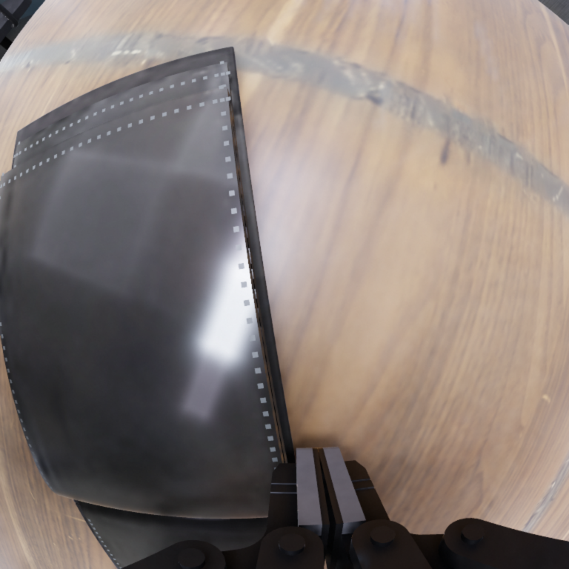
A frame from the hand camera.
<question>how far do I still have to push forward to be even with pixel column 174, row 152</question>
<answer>0.2 in</answer>
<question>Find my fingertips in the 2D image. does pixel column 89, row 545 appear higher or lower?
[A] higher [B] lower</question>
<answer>[B] lower</answer>
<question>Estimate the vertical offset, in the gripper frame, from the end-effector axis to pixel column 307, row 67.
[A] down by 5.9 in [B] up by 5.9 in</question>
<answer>[B] up by 5.9 in</answer>
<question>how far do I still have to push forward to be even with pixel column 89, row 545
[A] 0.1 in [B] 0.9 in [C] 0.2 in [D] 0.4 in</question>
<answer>[B] 0.9 in</answer>
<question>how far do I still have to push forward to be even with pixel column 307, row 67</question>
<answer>0.8 in</answer>
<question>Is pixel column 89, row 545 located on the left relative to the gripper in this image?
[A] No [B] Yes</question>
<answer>[B] Yes</answer>
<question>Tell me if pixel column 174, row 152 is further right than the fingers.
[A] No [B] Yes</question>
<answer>[A] No</answer>
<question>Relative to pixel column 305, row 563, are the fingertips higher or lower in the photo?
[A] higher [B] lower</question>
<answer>[A] higher</answer>
